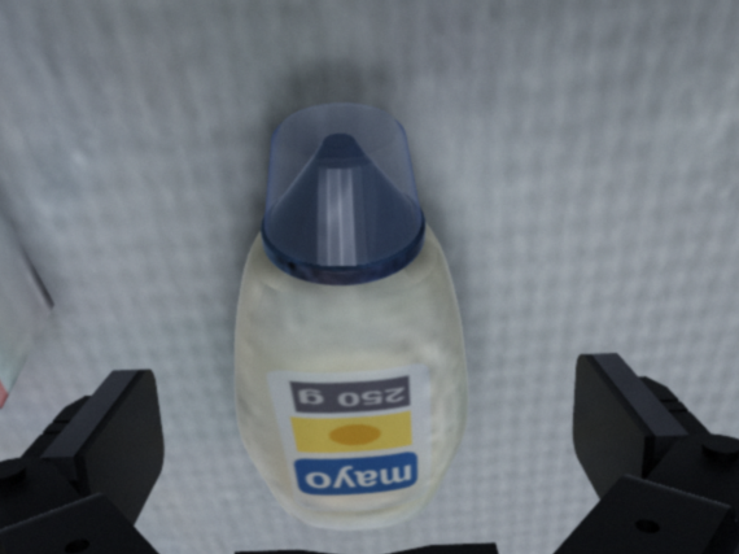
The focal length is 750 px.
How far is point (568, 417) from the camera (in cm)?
29.6
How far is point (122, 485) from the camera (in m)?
0.126
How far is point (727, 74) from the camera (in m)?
0.205
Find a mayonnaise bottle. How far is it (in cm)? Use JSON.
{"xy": [318, 428], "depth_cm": 22.9}
